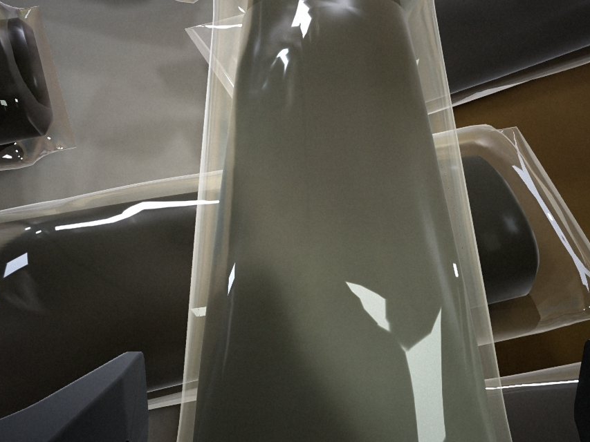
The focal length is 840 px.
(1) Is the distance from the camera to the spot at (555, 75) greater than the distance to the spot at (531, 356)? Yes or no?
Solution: yes
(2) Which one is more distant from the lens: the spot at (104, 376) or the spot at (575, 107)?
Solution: spot at (575, 107)
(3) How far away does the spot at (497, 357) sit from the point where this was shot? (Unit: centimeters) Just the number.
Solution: 18.6
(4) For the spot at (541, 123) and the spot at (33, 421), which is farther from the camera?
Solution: spot at (541, 123)
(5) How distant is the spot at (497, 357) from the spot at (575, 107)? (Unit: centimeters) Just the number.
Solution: 9.4
